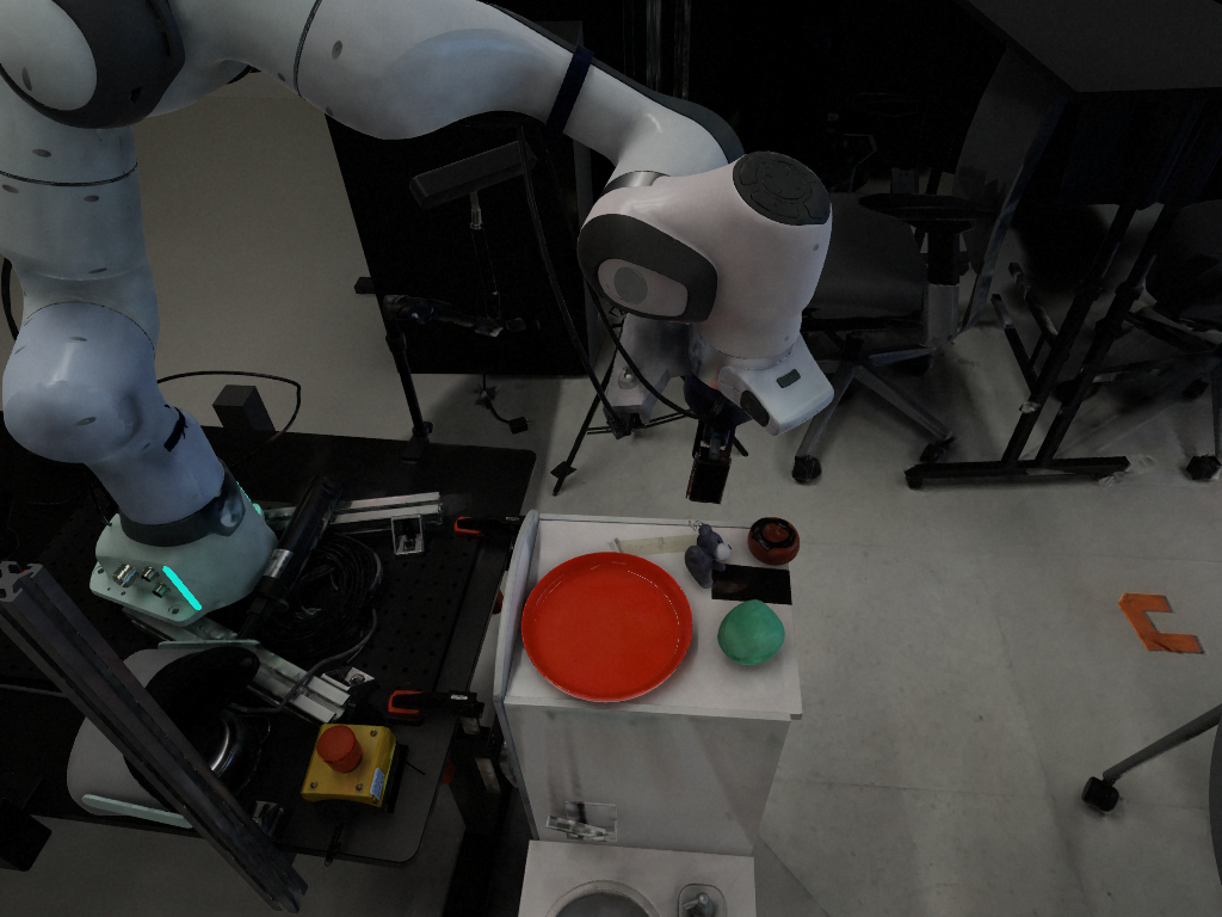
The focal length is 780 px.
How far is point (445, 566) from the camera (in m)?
1.035
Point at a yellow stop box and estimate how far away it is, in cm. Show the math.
Position in the image: (371, 755)
Edge pixels: (310, 760), (400, 783)
Span in pixels = √((400 - 310)² + (783 - 760)²) = 93 px
Actual span ≈ 9.8 cm
Depth = focal length · actual span / span in pixels = 780 · 9.8 / 93 = 82.2 cm
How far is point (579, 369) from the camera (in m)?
2.444
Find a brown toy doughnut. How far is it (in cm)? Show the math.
Position in the image: (765, 534)
Edge pixels: (747, 541), (799, 541)
Span in pixels = 799 - 747 = 52 px
Actual span ≈ 5.9 cm
Depth = focal length · actual span / span in pixels = 780 · 5.9 / 52 = 88.5 cm
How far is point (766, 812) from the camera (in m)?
1.498
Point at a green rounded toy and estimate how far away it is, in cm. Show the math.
Position in the image: (754, 620)
Edge pixels: (728, 657), (773, 611)
Span in pixels = √((773 - 728)² + (657 - 611)²) = 64 px
Actual span ≈ 6.6 cm
Depth = focal length · actual span / span in pixels = 780 · 6.6 / 64 = 80.4 cm
